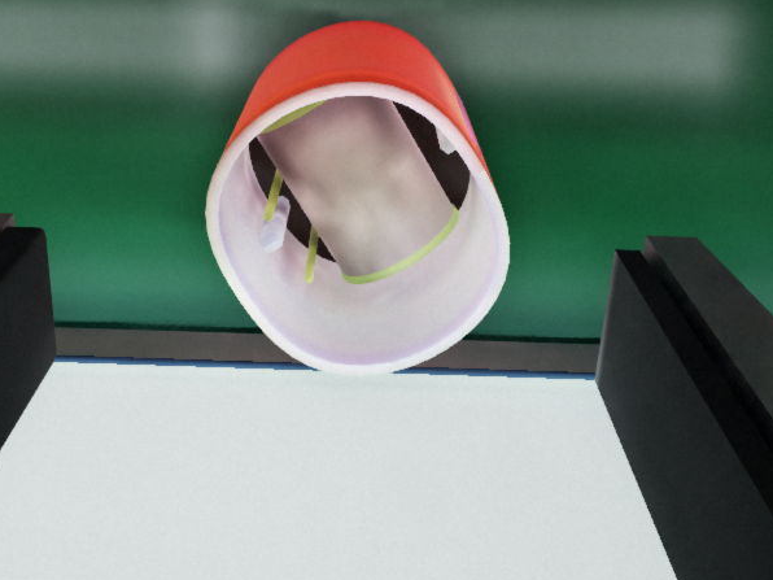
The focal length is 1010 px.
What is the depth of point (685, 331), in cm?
6.7
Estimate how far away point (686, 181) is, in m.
0.130
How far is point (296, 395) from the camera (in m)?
0.136
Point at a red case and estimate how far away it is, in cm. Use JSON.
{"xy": [344, 243], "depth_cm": 11.6}
